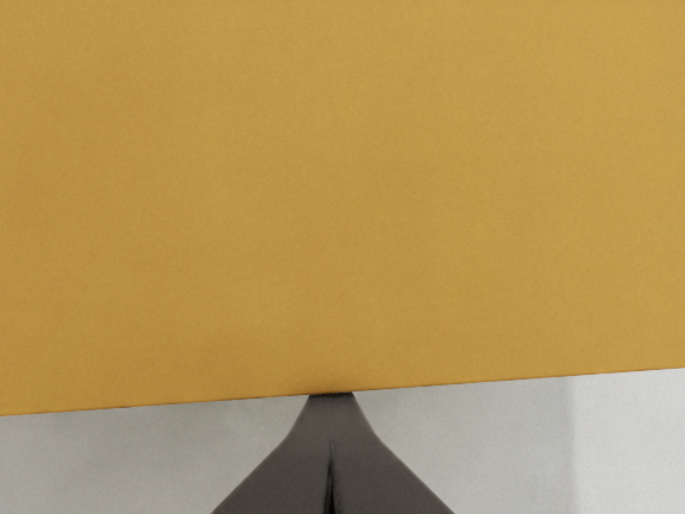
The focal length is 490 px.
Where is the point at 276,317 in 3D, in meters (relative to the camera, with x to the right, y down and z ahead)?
(-0.013, 0.012, 0.093)

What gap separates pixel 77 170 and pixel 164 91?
0.88 inches

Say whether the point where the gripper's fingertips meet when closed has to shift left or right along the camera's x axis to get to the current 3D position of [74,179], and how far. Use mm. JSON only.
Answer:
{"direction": "left", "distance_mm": 48}

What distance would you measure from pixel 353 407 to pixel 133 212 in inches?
2.18

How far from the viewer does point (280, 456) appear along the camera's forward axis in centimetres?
7.2

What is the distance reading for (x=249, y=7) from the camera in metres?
0.093

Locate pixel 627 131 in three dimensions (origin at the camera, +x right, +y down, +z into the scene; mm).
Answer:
(56, -25, 99)

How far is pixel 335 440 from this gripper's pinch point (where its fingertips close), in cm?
3.9

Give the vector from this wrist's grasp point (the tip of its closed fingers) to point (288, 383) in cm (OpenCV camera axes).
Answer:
(-0.8, -0.8, -2.2)

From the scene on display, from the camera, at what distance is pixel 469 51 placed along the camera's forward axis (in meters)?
0.096

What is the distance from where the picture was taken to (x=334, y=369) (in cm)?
9.4

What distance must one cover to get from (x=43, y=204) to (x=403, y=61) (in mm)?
74

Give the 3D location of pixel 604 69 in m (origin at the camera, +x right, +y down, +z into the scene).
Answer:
(0.052, -0.037, 0.098)

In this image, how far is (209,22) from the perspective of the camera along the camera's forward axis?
3.62 inches

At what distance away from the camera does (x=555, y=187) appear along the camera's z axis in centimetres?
9.8

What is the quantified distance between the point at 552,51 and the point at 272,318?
0.248 ft

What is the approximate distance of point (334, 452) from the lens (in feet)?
0.240

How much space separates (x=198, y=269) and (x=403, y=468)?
0.051m

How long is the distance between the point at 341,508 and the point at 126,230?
0.207 feet

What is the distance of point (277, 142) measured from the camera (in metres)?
0.093

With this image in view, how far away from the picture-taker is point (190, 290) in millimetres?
92
